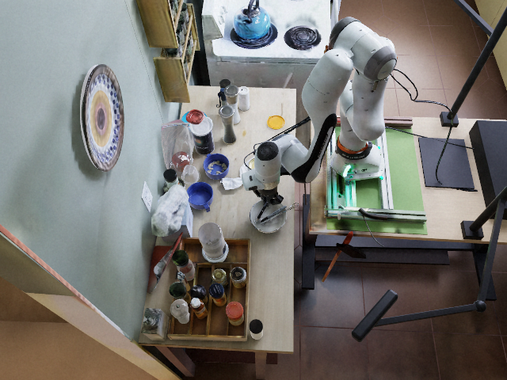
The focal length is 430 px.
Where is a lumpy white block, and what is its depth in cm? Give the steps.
Location: (167, 221)
Edge pixels: (161, 236), (176, 184)
Size in pixels = sqrt((176 - 161)^2 + (236 - 184)^2) = 54 px
True size: about 18.9 cm
Depth = focal length * true size / size in pixels = 430 * 18.9 / 54 = 150.5 cm
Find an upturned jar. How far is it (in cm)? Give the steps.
Location: (213, 234)
Edge pixels: (201, 244), (223, 236)
Size in pixels = sqrt((223 - 201)^2 + (244 - 236)^2) = 23 px
True size: about 7.7 cm
Depth = focal length * true size / size in pixels = 430 * 7.7 / 23 = 144.0 cm
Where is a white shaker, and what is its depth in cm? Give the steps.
Location: (245, 99)
Edge pixels: (244, 86), (244, 111)
Size in pixels = 111 - 86 = 25 px
True size: about 11.8 cm
Depth = focal length * true size / size in pixels = 430 * 11.8 / 25 = 203.0 cm
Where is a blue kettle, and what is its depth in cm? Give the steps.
Location: (260, 28)
Edge pixels: (236, 33), (266, 11)
Size in pixels = sqrt((266 - 236)^2 + (33 - 11)^2) = 37 px
True size: about 18.8 cm
Depth = focal length * true size / size in pixels = 430 * 18.8 / 37 = 218.5 cm
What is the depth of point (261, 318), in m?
1.505
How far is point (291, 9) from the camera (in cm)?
236.4
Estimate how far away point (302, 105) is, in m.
2.455
